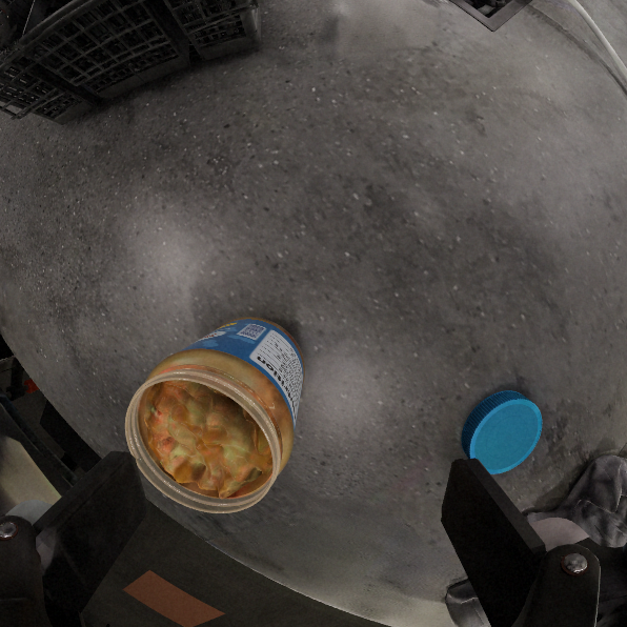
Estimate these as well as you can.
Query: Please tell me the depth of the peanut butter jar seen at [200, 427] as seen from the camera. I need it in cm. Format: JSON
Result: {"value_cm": 13.2}
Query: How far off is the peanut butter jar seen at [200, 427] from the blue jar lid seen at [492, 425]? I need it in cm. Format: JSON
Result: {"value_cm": 21.3}
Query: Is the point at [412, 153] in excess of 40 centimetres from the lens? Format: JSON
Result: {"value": false}
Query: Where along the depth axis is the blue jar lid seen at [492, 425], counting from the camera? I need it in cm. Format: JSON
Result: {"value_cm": 22.0}
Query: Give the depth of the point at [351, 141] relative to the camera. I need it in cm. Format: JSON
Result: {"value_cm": 21.0}
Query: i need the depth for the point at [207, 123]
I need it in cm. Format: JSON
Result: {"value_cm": 21.1}
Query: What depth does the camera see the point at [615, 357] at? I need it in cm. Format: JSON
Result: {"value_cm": 22.5}
